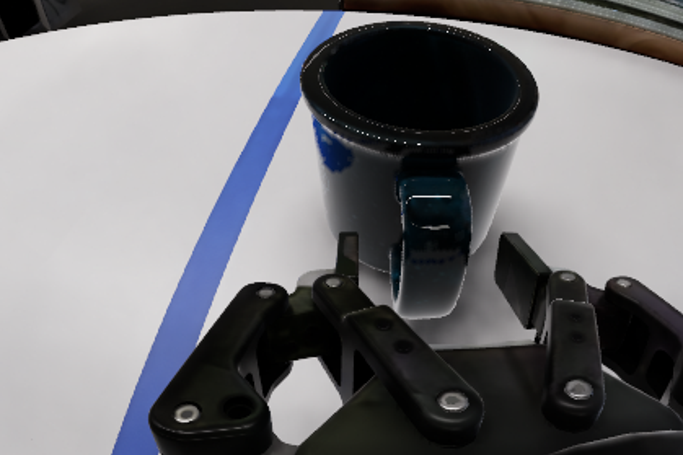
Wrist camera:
Is the spot at pixel 155,268 on the gripper's line, within 2 inches?
A. No B. Yes
A. No
Horizontally speaking, is the spot at pixel 116,90 right of the tool tip?
A. Yes B. No
B. No
The spot at pixel 188,176 sits on which side of the fingers, left or right?
A. right B. left
B. left
Please estimate how far the spot at pixel 155,268 lies ahead of the gripper tips along its pointing axis.
A. 1.9 inches B. 3.7 inches C. 2.6 inches D. 1.3 inches
A. 1.9 inches
Give me the range from the camera to the spot at pixel 116,90.
A. 13.9 inches B. 6.5 inches
A. 13.9 inches
the depth at the spot at pixel 188,176?
A. 7.1 inches B. 10.8 inches C. 4.7 inches D. 3.1 inches
B. 10.8 inches
